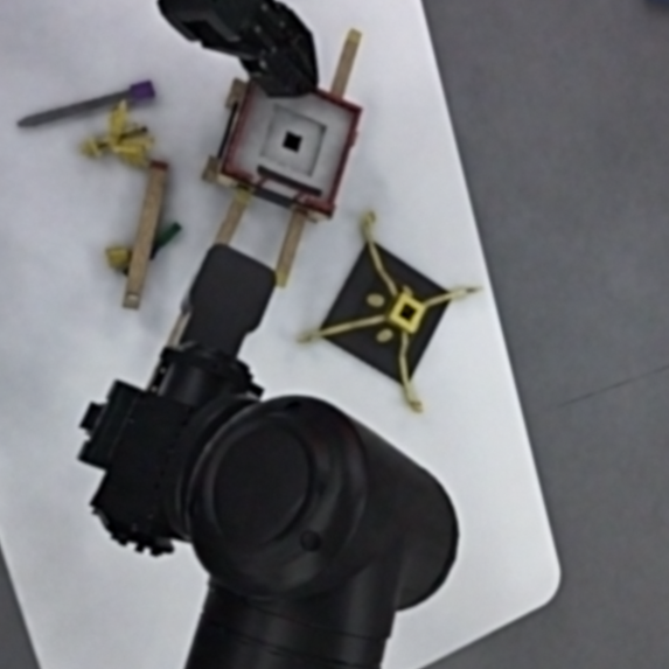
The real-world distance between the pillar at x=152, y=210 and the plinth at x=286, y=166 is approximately 0.14 meters.
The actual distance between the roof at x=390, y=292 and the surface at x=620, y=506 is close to 1.51 meters.
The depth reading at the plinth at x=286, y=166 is 0.62 meters.
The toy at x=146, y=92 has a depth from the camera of 0.64 meters.
